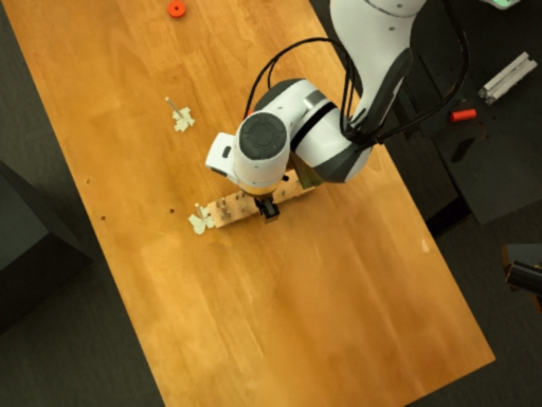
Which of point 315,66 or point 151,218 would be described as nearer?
point 151,218

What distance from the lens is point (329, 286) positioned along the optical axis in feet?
4.035

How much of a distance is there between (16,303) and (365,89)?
1242mm

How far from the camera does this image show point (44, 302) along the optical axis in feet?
6.129

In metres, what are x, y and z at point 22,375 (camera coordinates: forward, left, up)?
(1.818, 0.708, -0.490)

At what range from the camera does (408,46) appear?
2.769 feet

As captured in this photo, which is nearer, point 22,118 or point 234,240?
point 234,240

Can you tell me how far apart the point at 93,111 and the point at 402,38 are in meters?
0.712

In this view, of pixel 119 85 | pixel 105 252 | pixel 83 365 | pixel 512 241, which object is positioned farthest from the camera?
pixel 512 241

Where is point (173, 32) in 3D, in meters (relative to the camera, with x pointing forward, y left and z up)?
(1.344, 0.206, 0.360)

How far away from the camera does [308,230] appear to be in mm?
1254

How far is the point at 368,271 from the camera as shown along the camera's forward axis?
123.9cm

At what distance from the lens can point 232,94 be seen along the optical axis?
1316 mm

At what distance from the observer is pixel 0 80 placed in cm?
202.7

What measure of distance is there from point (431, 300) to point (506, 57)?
550 mm

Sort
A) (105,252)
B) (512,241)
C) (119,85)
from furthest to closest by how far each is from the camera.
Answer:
(512,241) → (119,85) → (105,252)

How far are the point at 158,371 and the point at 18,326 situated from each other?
0.850 meters

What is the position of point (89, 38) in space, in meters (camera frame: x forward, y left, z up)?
(1.334, 0.380, 0.344)

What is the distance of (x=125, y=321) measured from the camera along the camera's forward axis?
6.115ft

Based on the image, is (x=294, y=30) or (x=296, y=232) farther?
(x=294, y=30)

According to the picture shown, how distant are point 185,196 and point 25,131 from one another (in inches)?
37.93

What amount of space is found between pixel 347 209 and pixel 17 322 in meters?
1.115

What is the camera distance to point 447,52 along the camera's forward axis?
53.52 inches
